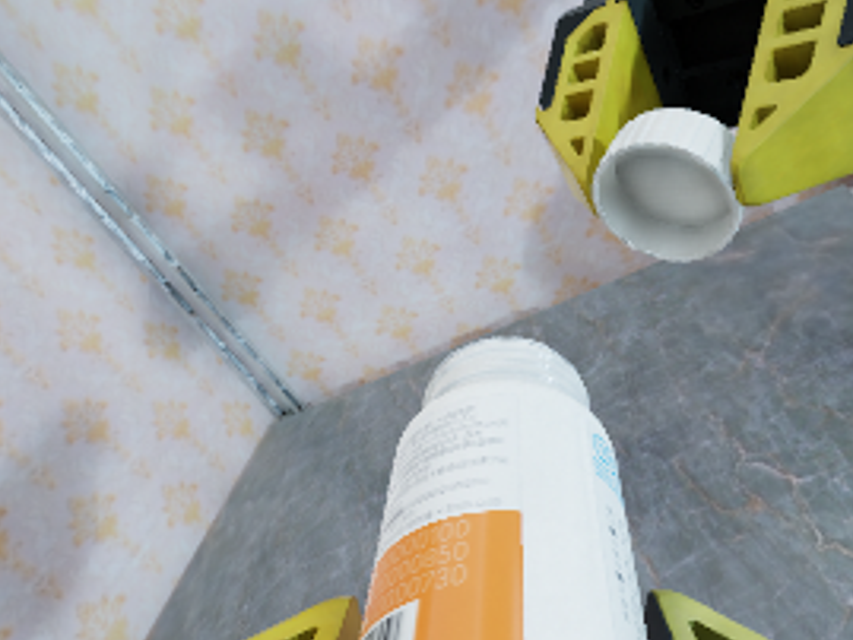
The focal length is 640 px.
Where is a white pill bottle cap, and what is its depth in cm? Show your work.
Pixel: (680, 160)
Opposite edges: (656, 111), (676, 259)
Apparent span = √((676 - 656)² + (259 - 111)²) = 149 px
Real span ≈ 4.3 cm
Distance = focal length · real span / apparent span = 640 · 4.3 / 149 = 18.5 cm
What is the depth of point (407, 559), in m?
0.091
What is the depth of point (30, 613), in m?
0.507
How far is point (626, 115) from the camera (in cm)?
19.7
